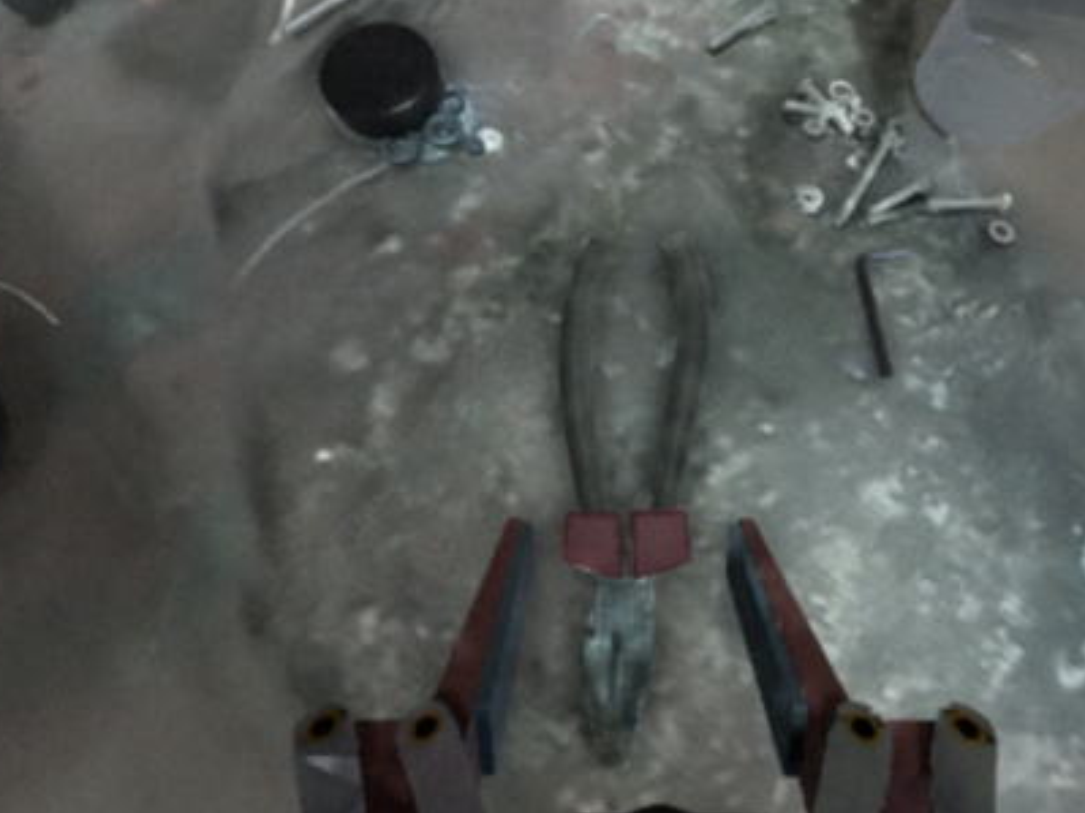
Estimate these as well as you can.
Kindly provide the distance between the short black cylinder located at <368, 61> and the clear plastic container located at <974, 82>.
23.2 centimeters.

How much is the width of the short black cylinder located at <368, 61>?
4.5 centimeters.

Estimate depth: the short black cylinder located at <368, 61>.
21.3 centimeters.

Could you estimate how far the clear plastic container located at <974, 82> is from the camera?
19.7 centimeters.

